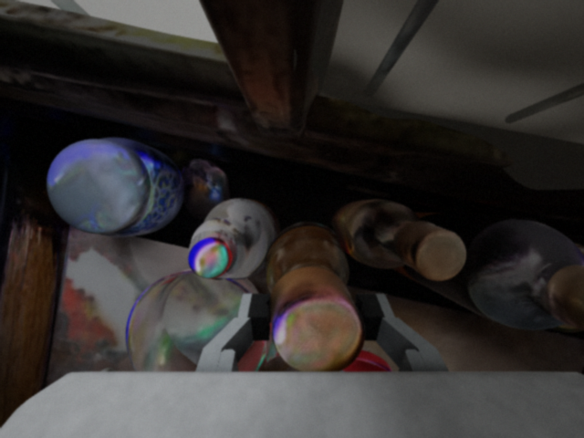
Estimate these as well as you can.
Q1. What is the forward (approach-axis) distance from the jaw tips to the bottle at pixel column 361, row 230 (m)? Just the number.
A1. 0.102

Q2. What is the forward (approach-axis) distance from the jaw tips to the rounded lid at pixel column 78, row 191 (m)? Just the number.
A2. 0.152

Q3. alignment move for the rounded lid at pixel column 78, row 191 (m)?
A3. 0.242 to the left, then 0.001 up

Q4. Should the hand be moved left or right to match up with the bottle at pixel column 361, row 230?
A4. right

